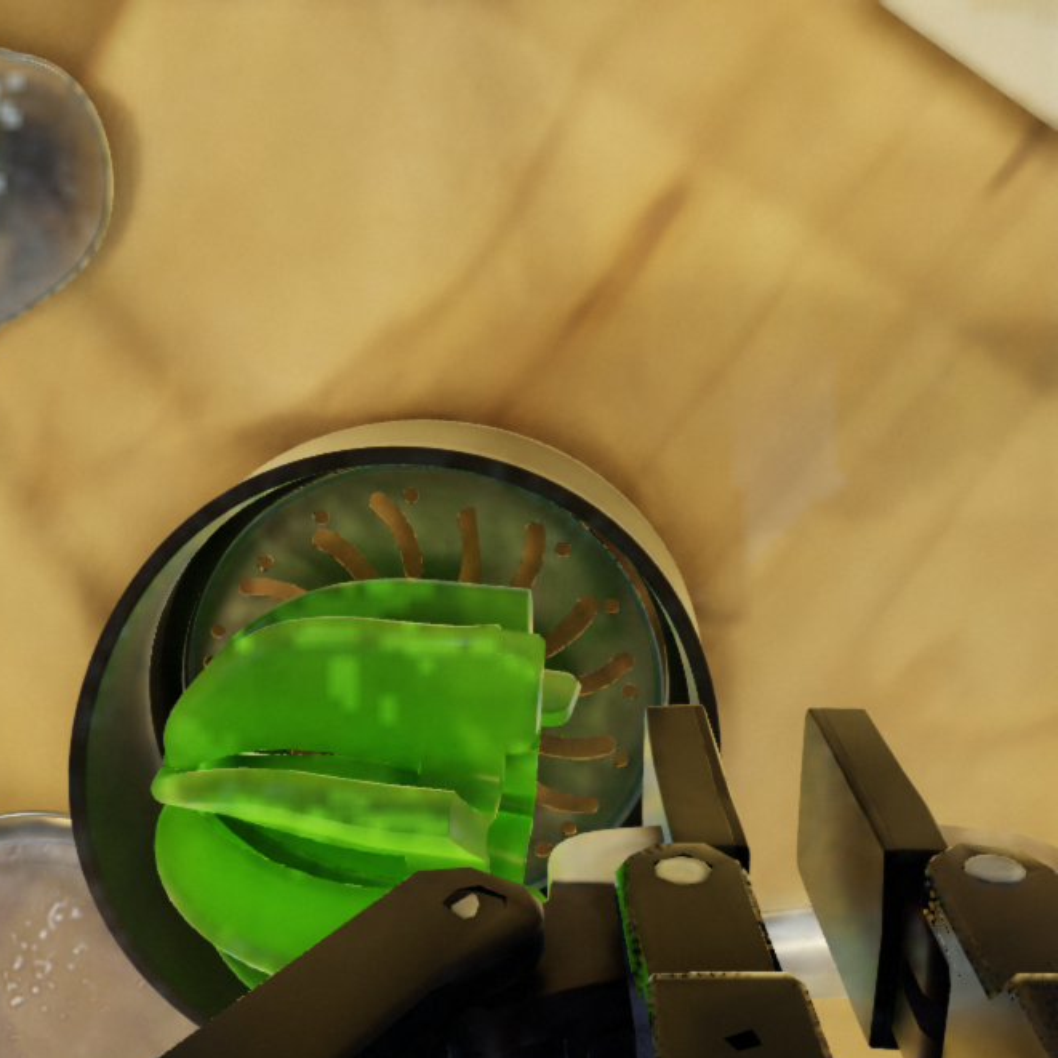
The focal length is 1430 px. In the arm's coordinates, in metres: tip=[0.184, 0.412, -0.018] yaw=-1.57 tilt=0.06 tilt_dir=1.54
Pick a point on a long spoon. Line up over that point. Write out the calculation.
Long spoon: at (5, 213)
Spot straight below the gripper: (721, 660)
Gap right in the picture ≈ -0.098 m
Gap up in the picture ≈ 0.065 m
Picture right, in the arm's axes = (cos(yaw), sin(yaw)) = (cos(-1.57), sin(-1.57)) = (0.001, -1.000)
Picture up, in the arm's axes = (-sin(yaw), cos(yaw)) = (1.000, 0.001)
Move = gap right * picture right + gap up * picture up = -0.098 * (0.001, -1.000) + 0.065 * (1.000, 0.001) = (0.065, 0.098) m
Goal = tip + move = (0.184, 0.412) + (0.065, 0.098) = (0.249, 0.510) m
Length of the move = sqrt(0.065^2 + 0.098^2) = 0.118 m
Lined up already (within 0.02 m)? 0.118 >= 0.02, so no
